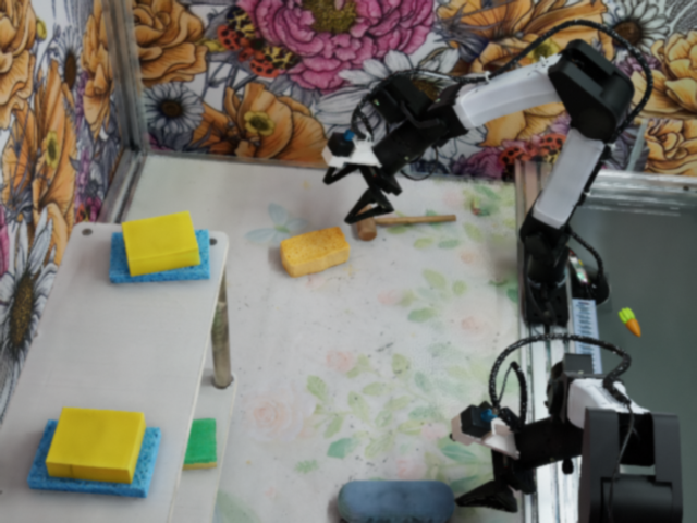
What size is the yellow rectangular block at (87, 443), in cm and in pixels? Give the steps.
Actual size: about 8.8 cm
Opposite edges: (52, 440), (140, 448)
Apparent size = sqrt((140 - 52)^2 + (448 - 440)^2) = 88 px
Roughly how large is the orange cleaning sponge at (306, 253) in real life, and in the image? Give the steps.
Actual size: about 11.5 cm
Opposite edges: (282, 261), (347, 242)
Apparent size = sqrt((347 - 282)^2 + (261 - 242)^2) = 68 px
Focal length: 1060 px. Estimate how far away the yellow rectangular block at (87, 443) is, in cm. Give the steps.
Depth = focal length * actual size / apparent size = 1060 * 8.8 / 88 = 106.0 cm
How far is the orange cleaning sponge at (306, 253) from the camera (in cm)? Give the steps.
Depth = focal length * actual size / apparent size = 1060 * 11.5 / 68 = 179.3 cm
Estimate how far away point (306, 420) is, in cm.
157.4
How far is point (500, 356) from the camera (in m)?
1.35
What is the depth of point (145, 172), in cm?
195.4
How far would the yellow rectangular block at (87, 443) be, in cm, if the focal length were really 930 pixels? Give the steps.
Depth = focal length * actual size / apparent size = 930 * 8.8 / 88 = 93.0 cm
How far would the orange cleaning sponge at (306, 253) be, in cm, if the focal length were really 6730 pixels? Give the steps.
Depth = focal length * actual size / apparent size = 6730 * 11.5 / 68 = 1138.2 cm
